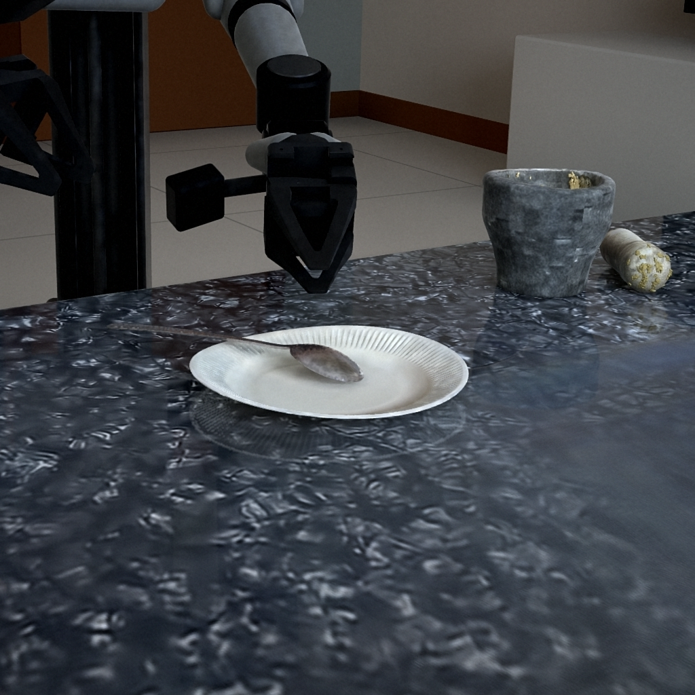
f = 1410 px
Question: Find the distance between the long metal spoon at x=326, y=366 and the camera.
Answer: About 936 mm.

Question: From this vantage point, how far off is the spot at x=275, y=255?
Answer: About 1075 mm.

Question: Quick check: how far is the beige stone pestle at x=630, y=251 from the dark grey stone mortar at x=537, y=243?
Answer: About 95 mm.

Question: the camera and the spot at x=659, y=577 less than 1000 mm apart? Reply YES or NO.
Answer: YES.

